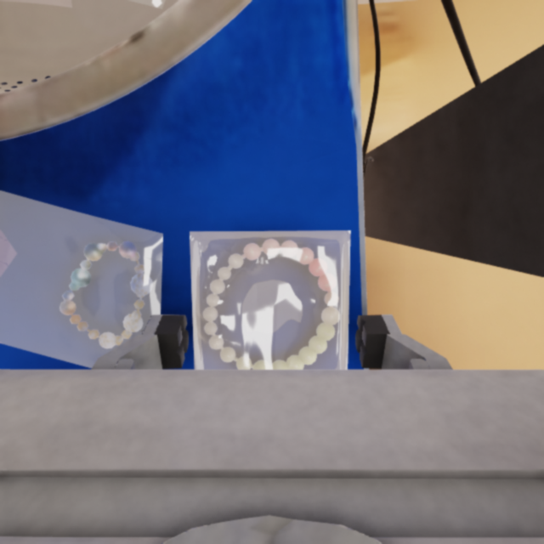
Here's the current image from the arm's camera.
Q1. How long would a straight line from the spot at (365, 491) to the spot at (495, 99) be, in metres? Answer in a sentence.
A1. The straight-line distance between the spot at (365, 491) and the spot at (495, 99) is 0.298 m.

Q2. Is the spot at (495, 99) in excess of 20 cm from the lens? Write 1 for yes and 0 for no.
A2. 1

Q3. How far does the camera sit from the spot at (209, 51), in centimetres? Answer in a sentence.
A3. The spot at (209, 51) sits 17.6 cm from the camera.

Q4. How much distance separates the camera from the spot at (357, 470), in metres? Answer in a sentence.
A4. The camera sees the spot at (357, 470) at a depth of 0.097 m.

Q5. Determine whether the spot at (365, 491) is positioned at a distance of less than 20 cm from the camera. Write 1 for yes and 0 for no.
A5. 1

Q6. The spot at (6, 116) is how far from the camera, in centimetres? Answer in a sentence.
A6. From the lens, the spot at (6, 116) is about 10.4 cm away.

